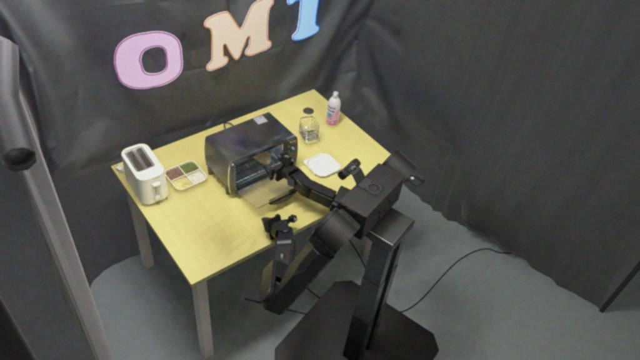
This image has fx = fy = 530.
Need depth of the white divided tray at (179, 190) from the camera. Answer in feet.
8 feet
Need depth of the silver wire basket at (309, 138) from the camera. Answer in feet.
9 feet
Need depth of the point at (384, 319) from the camera. Answer in feet.
9 feet
Need depth of the white plate at (322, 160) from the camera. Answer in feet.
9 feet
